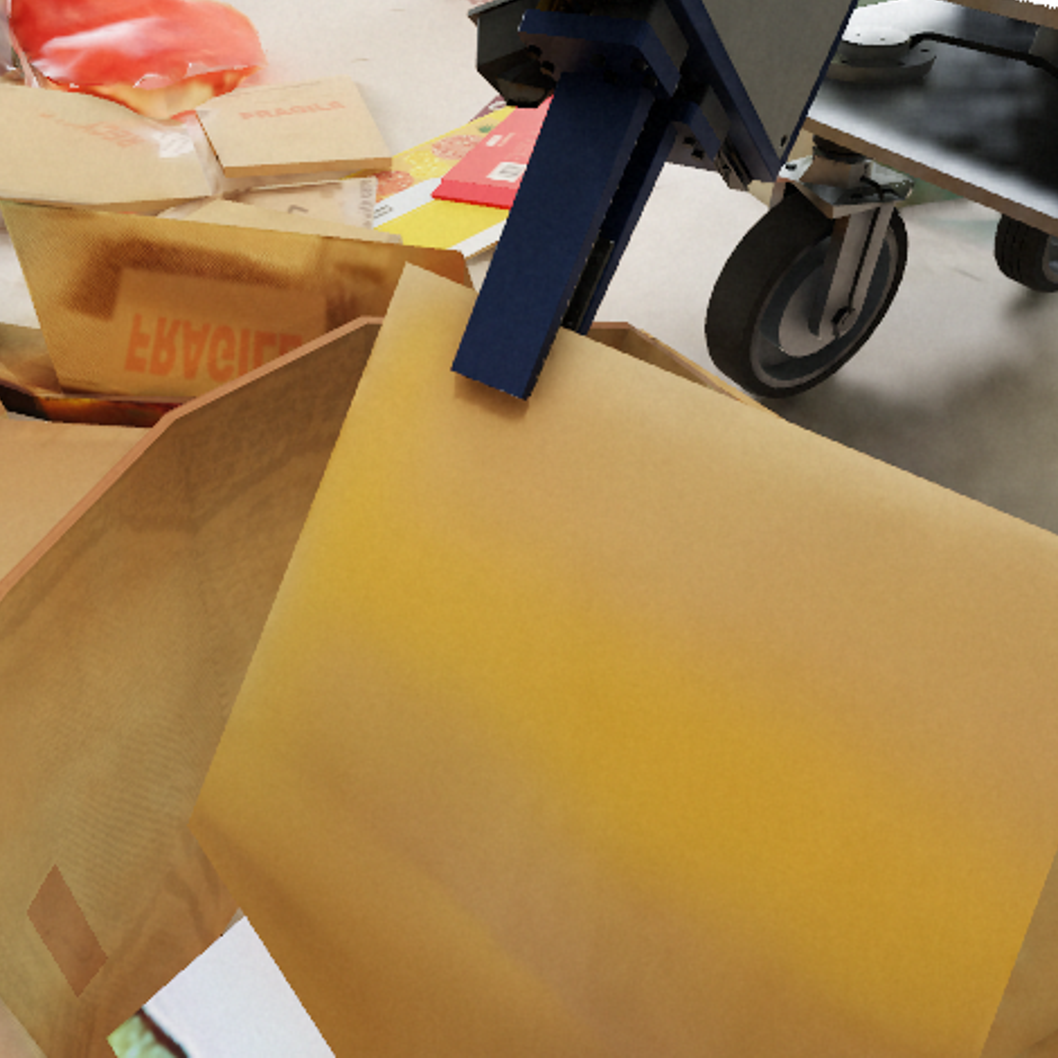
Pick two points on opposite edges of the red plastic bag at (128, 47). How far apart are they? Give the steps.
True size ≈ 40.9 cm
Edges: (20, 47), (261, 47)
Apparent size = 261 - 20 = 241 px
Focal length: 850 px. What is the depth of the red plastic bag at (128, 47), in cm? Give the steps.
Depth = focal length * true size / apparent size = 850 * 40.9 / 241 = 144.3 cm
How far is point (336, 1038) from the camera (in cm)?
25.9
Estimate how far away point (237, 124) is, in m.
1.246
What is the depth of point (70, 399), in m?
0.776
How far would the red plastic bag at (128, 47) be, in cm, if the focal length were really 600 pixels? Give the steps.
Depth = focal length * true size / apparent size = 600 * 40.9 / 241 = 101.8 cm
